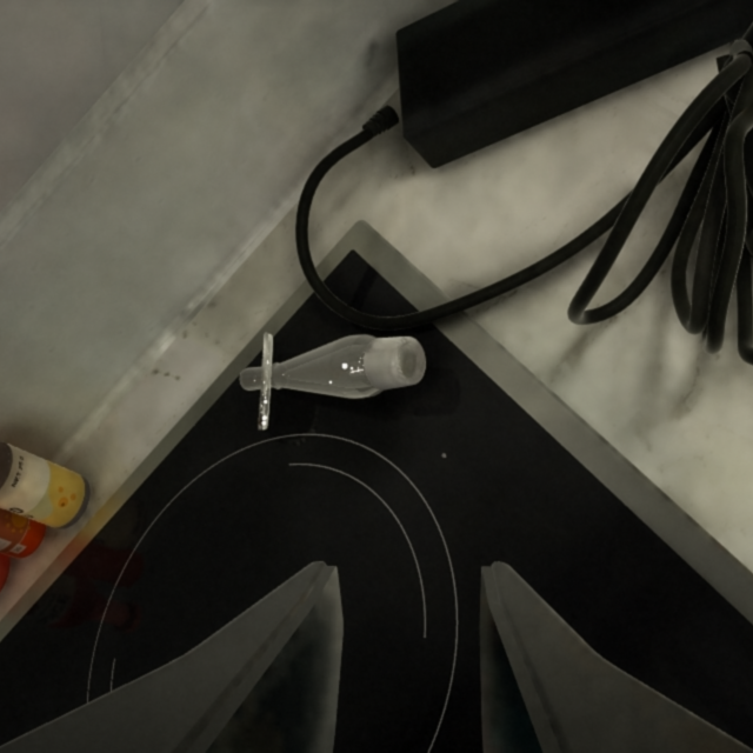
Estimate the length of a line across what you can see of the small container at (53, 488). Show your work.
Physical size: about 2.7 cm
Edge pixels: (18, 514), (39, 457)
Apparent size = sqrt((39 - 18)^2 + (514 - 457)^2) = 61 px
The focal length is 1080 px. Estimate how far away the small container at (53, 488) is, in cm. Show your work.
Distance = focal length * physical size / apparent size = 1080 * 2.7 / 61 = 47.8 cm
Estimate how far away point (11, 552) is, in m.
0.52
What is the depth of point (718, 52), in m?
0.44
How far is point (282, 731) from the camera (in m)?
0.08
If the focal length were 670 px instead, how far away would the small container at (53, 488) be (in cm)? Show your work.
Distance = focal length * physical size / apparent size = 670 * 2.7 / 61 = 29.7 cm
